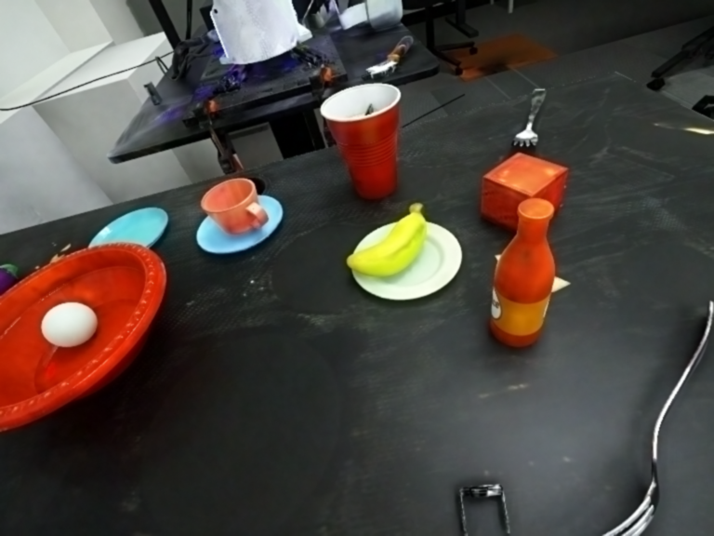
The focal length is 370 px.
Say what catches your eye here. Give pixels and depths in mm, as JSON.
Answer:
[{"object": "white ball", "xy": [65, 318], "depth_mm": 315}, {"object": "orange teacup", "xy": [241, 215], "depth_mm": 379}, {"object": "red cup", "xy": [376, 174], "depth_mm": 378}, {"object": "red-orange bottle", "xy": [516, 288], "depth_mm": 210}, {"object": "silver utensil", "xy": [651, 501], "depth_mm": 165}, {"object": "yellow banana", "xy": [380, 260], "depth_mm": 299}]

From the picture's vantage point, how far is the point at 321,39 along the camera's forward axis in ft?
2.684

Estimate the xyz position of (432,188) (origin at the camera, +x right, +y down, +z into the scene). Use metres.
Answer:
(0.082, -0.086, 0.397)

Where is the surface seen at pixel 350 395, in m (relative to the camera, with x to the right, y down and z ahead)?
(-0.005, 0.089, 0.253)

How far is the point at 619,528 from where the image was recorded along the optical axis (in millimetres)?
159

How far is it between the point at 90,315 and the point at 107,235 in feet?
0.552

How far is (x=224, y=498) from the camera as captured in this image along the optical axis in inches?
8.83

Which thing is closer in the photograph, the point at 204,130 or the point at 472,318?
the point at 472,318

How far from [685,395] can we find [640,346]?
0.112ft

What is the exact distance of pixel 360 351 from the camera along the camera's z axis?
276 millimetres

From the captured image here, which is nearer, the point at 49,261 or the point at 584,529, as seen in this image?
the point at 584,529

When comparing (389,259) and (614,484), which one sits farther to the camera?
(389,259)

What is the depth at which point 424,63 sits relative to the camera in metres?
0.624

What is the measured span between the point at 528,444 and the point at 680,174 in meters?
0.298

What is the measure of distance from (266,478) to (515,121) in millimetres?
465

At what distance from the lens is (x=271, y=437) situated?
0.244 meters

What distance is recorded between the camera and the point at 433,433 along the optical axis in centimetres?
22.5

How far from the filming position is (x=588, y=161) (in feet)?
1.225
